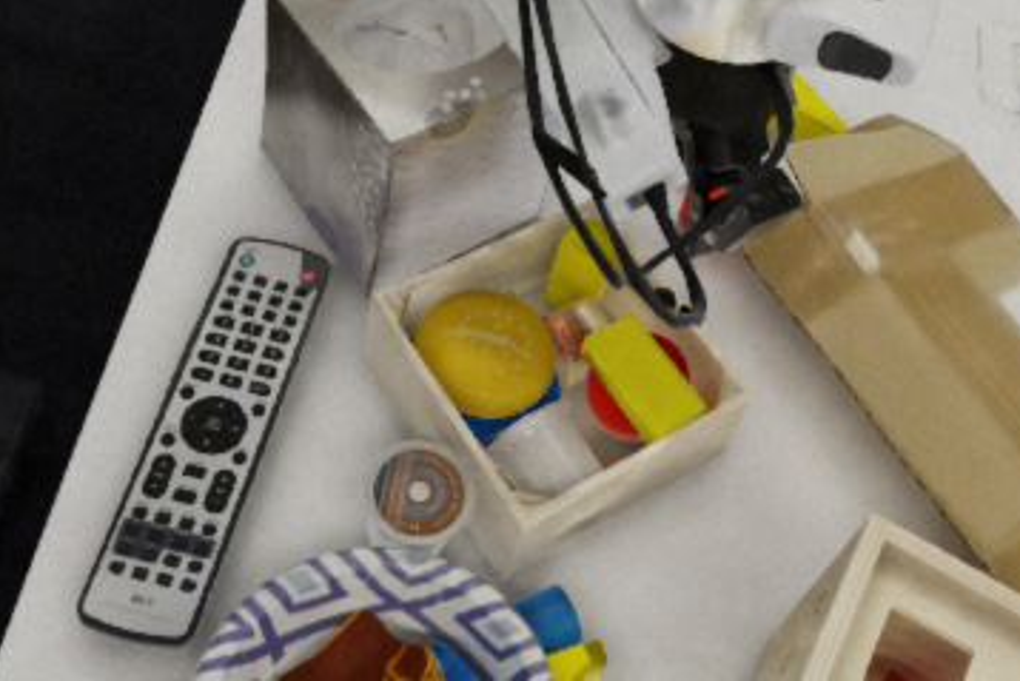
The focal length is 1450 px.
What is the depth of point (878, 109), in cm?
89.8
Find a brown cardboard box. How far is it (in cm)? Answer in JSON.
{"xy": [958, 400], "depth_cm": 70.9}
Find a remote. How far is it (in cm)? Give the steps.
Location: (203, 428)
Opposite edges: (127, 643), (279, 242)
Size in pixels = sqrt((279 - 127)^2 + (643 - 242)^2) = 429 px
Actual size ≈ 20.5 cm
Depth = focal length * actual size / size in pixels = 1450 * 20.5 / 429 = 69.3 cm
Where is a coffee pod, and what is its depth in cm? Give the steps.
Location: (437, 480)
Opposite edges: (365, 488), (472, 503)
Size in pixels = sqrt((472 - 365)^2 + (503 - 488)^2) = 108 px
Actual size ≈ 4.7 cm
Depth = focal length * actual size / size in pixels = 1450 * 4.7 / 108 = 63.1 cm
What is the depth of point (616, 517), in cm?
69.7
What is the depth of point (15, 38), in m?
1.740
